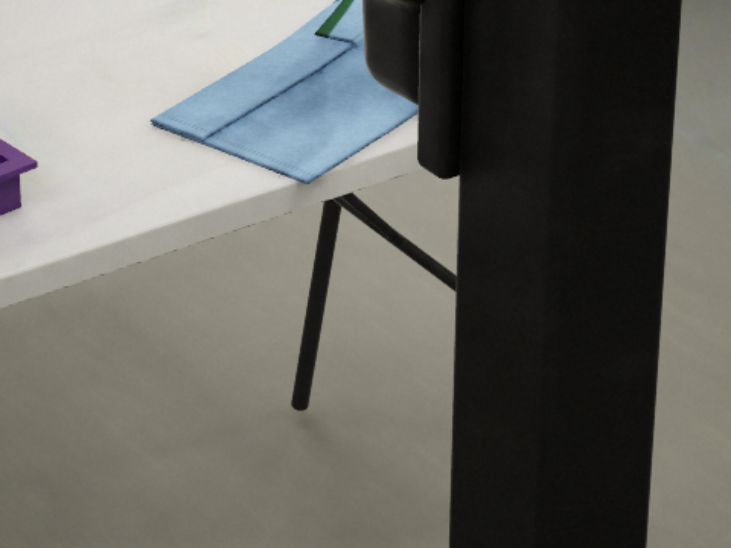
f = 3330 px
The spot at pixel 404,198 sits 17 feet from the camera.
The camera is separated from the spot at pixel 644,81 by 10 feet.
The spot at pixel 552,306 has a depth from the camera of 11 feet.
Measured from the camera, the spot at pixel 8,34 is 13 feet away.
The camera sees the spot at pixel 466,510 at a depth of 11 feet.
